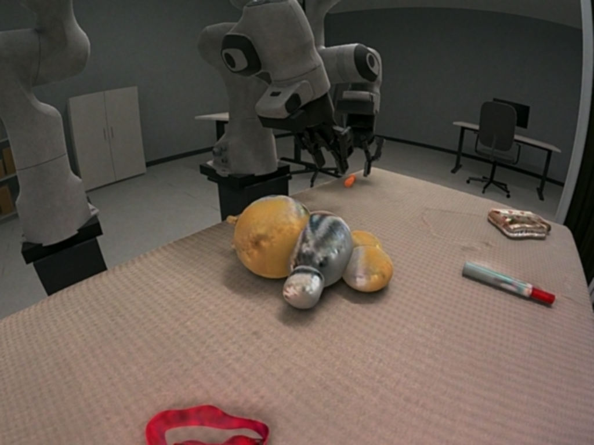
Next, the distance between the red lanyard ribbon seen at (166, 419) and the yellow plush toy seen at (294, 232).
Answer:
22.9 cm.
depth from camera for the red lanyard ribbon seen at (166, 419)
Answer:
17.1 cm.
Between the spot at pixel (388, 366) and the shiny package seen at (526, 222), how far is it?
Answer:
46.5 cm.
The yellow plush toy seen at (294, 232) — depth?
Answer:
31.5 cm.
